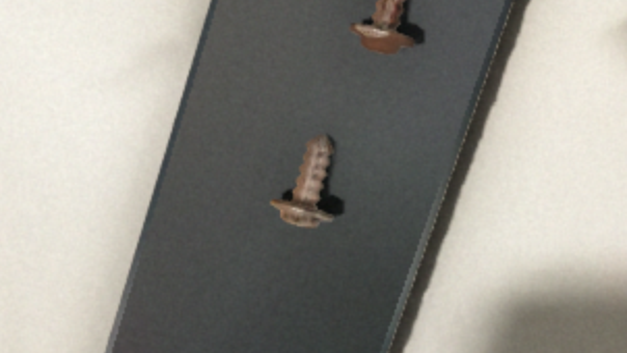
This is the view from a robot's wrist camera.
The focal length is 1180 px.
How far does the camera sit from the spot at (x=335, y=100)? A rough figure will do. Reply in plain English.
Answer:
The depth is 14 cm.
what is distance of the spot at (x=135, y=106) to the camera
A rough figure will do. Reply in plain English.
Answer:
Depth: 15 cm.
From this vantage point, how far off is the spot at (x=133, y=15)? A rough figure will do. Reply in plain English.
Answer:
Estimated at 15 cm.
